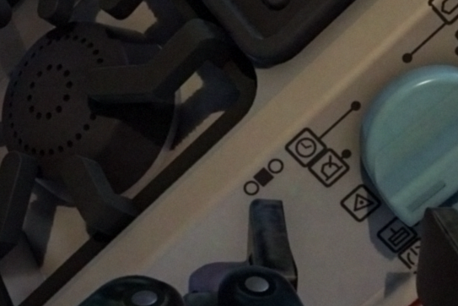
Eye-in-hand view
depth at the point at (5, 204) = 0.236m
lateral correction for the point at (74, 127) = Left
the point at (5, 204) L-R distance from jaws = 0.096m left
tool-frame up/down offset to the point at (74, 127) = 0.002m up
remaining TCP advance to the point at (74, 127) = 0.082m
